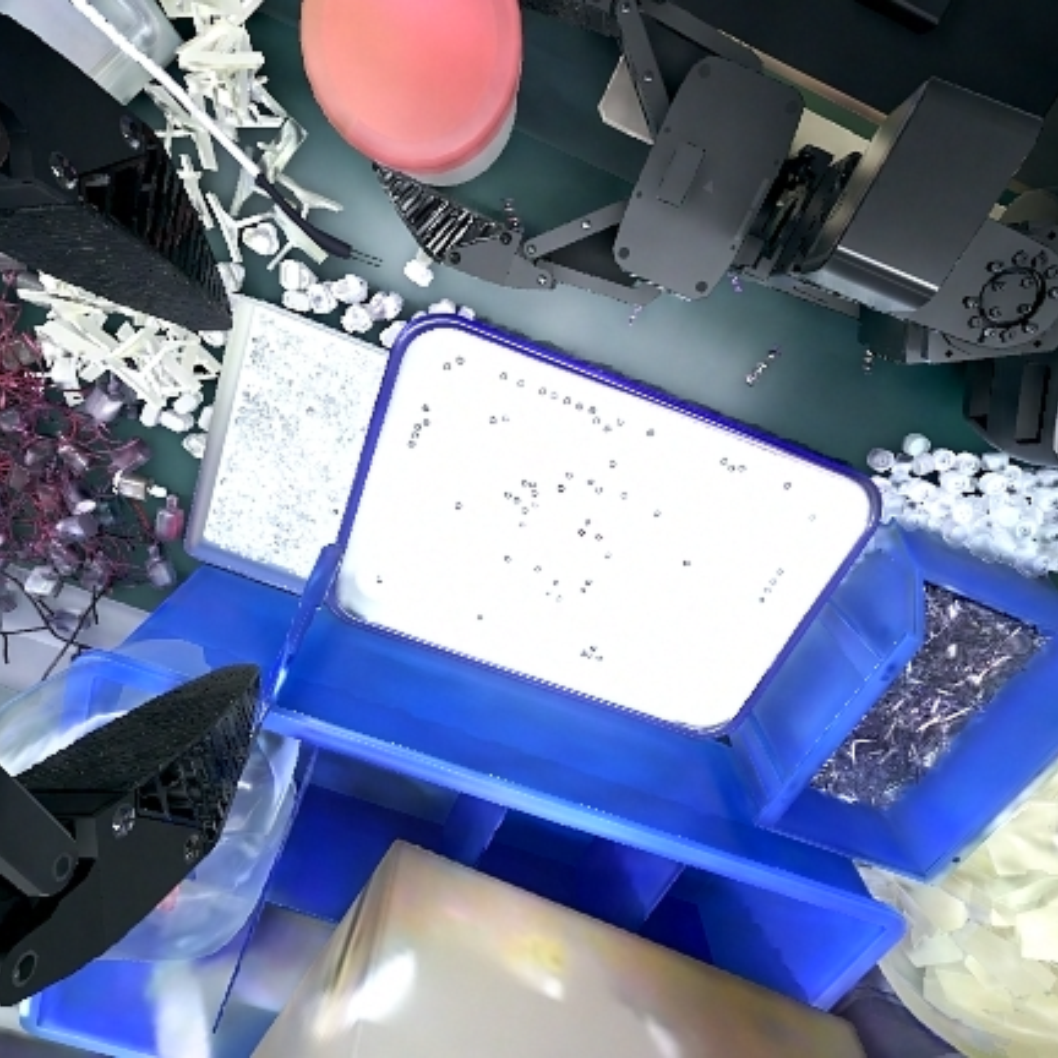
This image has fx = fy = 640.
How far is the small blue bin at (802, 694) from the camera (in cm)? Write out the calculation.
Actual span ~ 20.6 cm
Edges: (830, 852), (1026, 577)
Apparent span = sqrt((1026 - 830)**2 + (852 - 577)**2) = 338 px
Distance from the camera = focal length * actual span / apparent span = 640 * 20.6 / 338 = 39.0 cm
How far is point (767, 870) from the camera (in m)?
0.356
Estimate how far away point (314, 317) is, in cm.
36.2
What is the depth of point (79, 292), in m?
0.339
